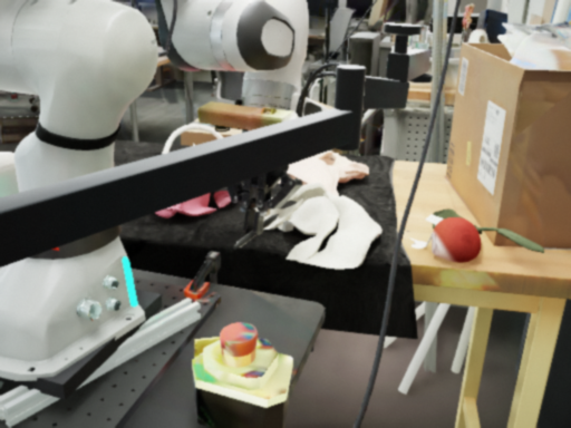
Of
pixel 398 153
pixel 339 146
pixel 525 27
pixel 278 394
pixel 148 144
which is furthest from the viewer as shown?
pixel 398 153

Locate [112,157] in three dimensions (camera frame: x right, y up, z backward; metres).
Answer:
(-0.207, 0.067, -0.697)

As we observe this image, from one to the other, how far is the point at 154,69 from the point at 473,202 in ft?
2.514

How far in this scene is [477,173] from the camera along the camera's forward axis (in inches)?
45.34

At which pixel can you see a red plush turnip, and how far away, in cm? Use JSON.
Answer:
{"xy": [451, 232], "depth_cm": 96.7}

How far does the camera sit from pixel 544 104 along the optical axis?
3.104 ft

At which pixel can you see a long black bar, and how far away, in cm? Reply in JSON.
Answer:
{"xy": [36, 229], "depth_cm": 27.9}

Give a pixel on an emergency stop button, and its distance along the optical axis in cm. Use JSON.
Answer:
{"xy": [230, 363], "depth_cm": 62.6}

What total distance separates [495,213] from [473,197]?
0.141 m

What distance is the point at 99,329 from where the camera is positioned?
0.712m

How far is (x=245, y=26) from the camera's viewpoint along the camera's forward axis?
74.2 centimetres

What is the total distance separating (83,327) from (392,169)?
0.916 meters

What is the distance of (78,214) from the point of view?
0.295 m

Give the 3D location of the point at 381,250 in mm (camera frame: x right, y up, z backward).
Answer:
(166, -63, -1008)

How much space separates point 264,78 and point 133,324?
38.3cm

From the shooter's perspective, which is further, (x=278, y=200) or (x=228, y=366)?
(x=278, y=200)

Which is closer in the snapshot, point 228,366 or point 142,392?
point 228,366

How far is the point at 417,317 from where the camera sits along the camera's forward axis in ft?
7.176

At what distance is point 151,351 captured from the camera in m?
0.757

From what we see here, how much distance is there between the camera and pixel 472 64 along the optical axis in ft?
3.958

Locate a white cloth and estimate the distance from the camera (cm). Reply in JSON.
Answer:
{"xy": [356, 220], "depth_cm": 104.1}
